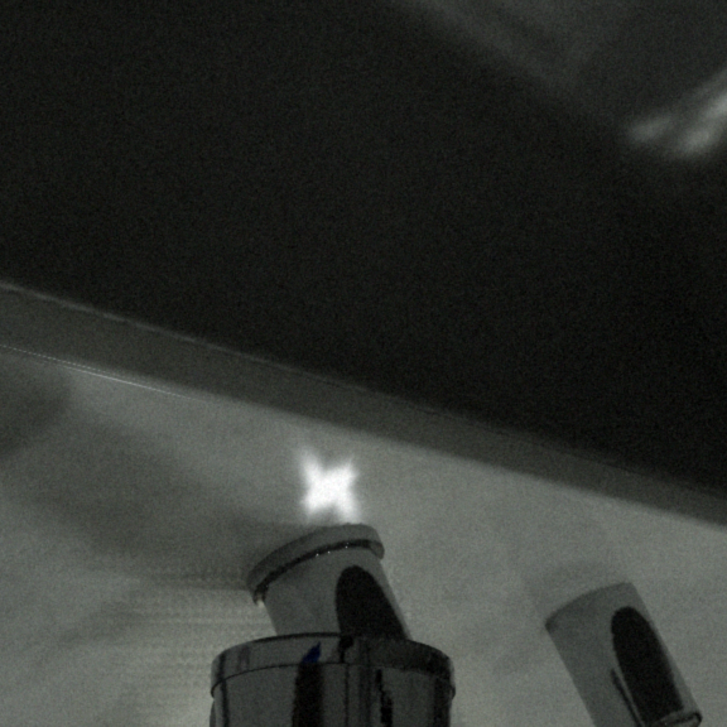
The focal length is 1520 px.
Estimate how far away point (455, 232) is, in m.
0.607
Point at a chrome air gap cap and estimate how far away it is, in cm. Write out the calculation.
Location: (629, 648)
Endpoints: (578, 692), (667, 647)
Size in pixels = √((667 − 578)² + (692 − 647)²) = 100 px
Physical size ≈ 4.3 cm
Depth = focal length × physical size / size in pixels = 1520 × 4.3 / 100 = 65.4 cm
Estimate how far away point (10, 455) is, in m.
0.396
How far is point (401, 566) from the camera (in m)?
0.558
